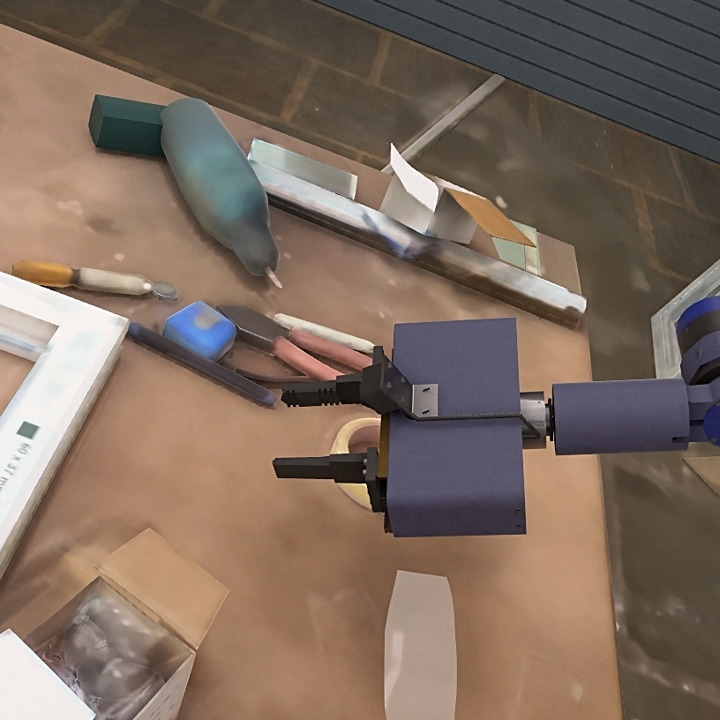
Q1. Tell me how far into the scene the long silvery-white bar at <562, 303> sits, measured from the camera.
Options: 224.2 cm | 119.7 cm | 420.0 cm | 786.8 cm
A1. 119.7 cm

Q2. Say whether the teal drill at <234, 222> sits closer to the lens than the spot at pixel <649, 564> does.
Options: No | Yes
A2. Yes

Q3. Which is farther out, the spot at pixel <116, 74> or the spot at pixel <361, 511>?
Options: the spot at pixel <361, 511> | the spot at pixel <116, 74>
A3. the spot at pixel <116, 74>

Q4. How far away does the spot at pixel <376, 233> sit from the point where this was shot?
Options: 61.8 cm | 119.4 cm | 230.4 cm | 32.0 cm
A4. 119.4 cm

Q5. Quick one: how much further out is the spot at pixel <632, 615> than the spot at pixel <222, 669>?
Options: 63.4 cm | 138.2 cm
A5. 138.2 cm

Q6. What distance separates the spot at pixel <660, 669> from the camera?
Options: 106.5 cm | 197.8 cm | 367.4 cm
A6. 197.8 cm

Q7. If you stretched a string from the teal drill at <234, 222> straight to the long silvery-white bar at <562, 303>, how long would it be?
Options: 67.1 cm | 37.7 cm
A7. 37.7 cm

